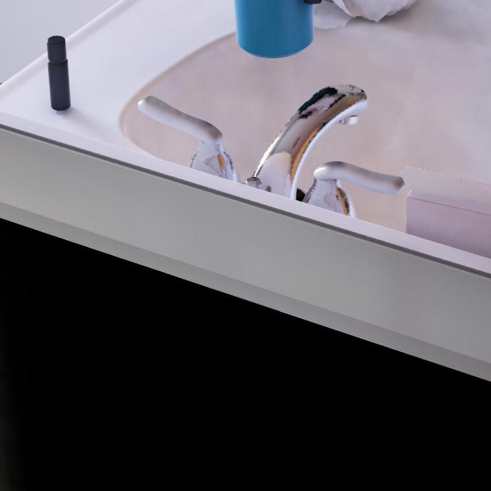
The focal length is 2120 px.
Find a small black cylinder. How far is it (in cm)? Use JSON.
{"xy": [59, 57], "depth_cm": 173.3}
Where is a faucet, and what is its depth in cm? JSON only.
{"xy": [291, 150], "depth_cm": 156.9}
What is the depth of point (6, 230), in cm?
170.3
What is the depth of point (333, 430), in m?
1.60
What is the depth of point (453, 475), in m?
1.55
